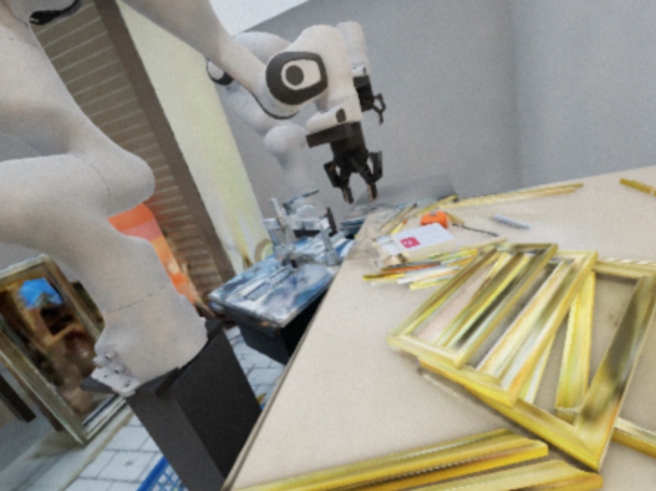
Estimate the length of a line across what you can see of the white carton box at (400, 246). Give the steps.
Actual size ≈ 19.5 cm
Endpoints: (370, 254), (452, 235)
Size in the image = sqrt((452 - 370)^2 + (254 - 235)^2) = 84 px
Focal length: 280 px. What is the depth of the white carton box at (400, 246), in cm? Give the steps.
Depth = focal length * actual size / size in the image = 280 * 19.5 / 84 = 65.0 cm
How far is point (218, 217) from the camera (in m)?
2.165
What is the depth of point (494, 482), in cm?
23.8
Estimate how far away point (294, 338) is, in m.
0.724
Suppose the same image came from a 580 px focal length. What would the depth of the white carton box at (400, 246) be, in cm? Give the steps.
Depth = focal length * actual size / size in the image = 580 * 19.5 / 84 = 134.6 cm
